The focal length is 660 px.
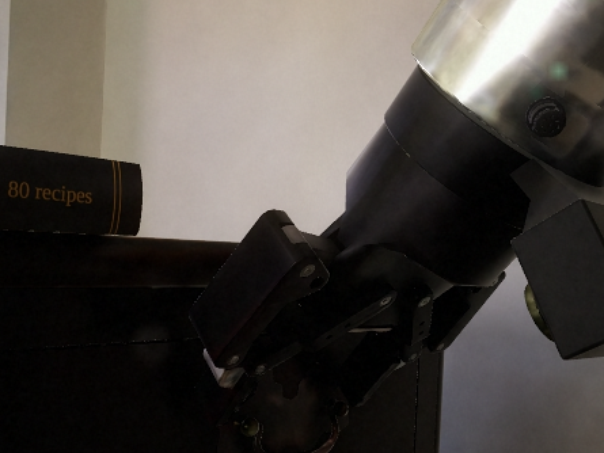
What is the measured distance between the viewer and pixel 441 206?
0.232 metres

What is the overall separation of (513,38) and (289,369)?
7.85 inches

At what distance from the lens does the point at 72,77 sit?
1476 mm

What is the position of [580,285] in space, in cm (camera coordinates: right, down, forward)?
(6.8, 1.5, 16.5)

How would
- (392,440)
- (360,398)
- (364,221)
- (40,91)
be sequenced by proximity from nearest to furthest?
(364,221) → (360,398) → (392,440) → (40,91)

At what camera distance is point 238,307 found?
24.0 centimetres

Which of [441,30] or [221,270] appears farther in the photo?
[221,270]

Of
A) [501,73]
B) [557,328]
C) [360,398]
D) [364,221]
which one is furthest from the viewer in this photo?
[360,398]

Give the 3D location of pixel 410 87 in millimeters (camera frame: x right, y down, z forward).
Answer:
(39, -50, 243)

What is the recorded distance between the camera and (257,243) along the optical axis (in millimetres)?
240

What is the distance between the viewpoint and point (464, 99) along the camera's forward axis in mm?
216

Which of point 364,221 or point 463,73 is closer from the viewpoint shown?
point 463,73

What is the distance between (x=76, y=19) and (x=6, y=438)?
4.620ft

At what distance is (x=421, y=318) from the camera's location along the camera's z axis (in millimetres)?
296

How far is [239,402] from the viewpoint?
28.0 centimetres

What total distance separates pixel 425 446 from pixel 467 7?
0.958ft

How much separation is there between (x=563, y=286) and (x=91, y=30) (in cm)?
151.4

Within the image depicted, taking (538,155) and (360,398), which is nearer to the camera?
(538,155)

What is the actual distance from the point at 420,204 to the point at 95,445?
0.535 feet

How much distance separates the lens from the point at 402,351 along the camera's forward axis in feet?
1.067

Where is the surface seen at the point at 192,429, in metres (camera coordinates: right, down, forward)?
(-0.051, 0.093, 0.298)

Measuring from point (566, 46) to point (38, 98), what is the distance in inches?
55.14

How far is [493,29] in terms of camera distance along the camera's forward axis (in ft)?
0.687
